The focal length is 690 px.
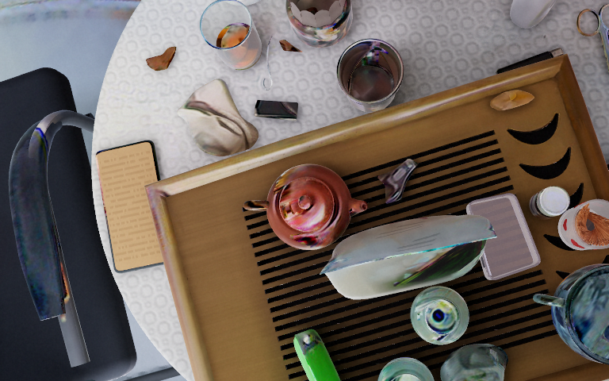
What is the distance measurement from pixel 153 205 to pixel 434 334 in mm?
325

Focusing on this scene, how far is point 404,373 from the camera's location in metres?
0.643

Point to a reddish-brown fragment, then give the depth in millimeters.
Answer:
[159,60], 831 millimeters

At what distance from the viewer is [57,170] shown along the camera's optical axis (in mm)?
1078

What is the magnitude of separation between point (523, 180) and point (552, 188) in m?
0.052

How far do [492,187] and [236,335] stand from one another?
0.309 metres

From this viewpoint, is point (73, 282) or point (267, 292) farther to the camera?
point (73, 282)

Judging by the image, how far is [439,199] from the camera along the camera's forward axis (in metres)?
0.741

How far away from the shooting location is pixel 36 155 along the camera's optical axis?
86.9cm

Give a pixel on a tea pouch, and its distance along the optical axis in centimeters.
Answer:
(371, 270), 58.1 centimeters

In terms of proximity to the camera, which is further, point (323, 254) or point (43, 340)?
point (43, 340)

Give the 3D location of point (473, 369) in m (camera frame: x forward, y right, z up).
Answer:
(0.659, 0.163, -0.172)

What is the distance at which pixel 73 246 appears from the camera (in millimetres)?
1062

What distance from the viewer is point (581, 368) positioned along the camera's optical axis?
26.70 inches

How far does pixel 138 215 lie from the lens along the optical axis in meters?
0.808

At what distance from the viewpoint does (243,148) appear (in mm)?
807

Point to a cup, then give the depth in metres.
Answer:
(375, 79), 0.799 metres

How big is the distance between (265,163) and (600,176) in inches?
13.64

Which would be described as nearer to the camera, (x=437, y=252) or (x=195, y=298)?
(x=437, y=252)

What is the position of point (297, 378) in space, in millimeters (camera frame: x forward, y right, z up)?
(711, -7, -194)

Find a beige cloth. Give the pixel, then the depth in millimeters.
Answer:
(210,105), 812 millimeters
